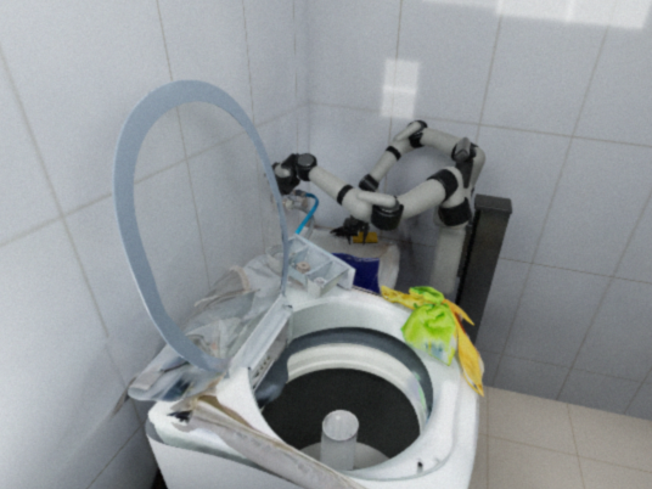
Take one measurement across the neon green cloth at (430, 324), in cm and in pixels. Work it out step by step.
Actual span ≈ 15.0 cm
Opposite edges: (407, 319), (455, 330)
Apparent span = √((455 − 407)² + (330 − 319)²) = 49 px
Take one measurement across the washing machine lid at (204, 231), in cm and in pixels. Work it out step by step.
Actual span ≈ 58.5 cm
Opposite edges: (160, 85), (243, 359)
Apparent span = √((243 − 160)² + (359 − 85)²) = 286 px
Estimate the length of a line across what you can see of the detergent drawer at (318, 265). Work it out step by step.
Actual span ≈ 13.1 cm
Opposite edges: (306, 288), (327, 251)
Apparent span = √((327 − 306)² + (288 − 251)²) = 43 px
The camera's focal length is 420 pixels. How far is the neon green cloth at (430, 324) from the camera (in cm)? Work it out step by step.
Depth = focal length × actual span / apparent span = 420 × 15.0 / 49 = 128.6 cm
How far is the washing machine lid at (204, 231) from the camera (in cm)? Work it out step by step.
Depth = focal length × actual span / apparent span = 420 × 58.5 / 286 = 85.9 cm
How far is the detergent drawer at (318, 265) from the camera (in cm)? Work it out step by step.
Depth = focal length × actual span / apparent span = 420 × 13.1 / 43 = 128.0 cm
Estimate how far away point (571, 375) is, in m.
2.22
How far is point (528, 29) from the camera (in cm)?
146.1
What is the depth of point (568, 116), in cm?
157.6
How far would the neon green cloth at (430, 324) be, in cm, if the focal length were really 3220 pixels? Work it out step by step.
Depth = focal length × actual span / apparent span = 3220 × 15.0 / 49 = 985.7 cm
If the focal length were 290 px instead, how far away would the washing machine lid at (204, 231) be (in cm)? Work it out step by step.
Depth = focal length × actual span / apparent span = 290 × 58.5 / 286 = 59.3 cm
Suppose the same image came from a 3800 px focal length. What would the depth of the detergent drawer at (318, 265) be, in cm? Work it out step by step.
Depth = focal length × actual span / apparent span = 3800 × 13.1 / 43 = 1157.7 cm
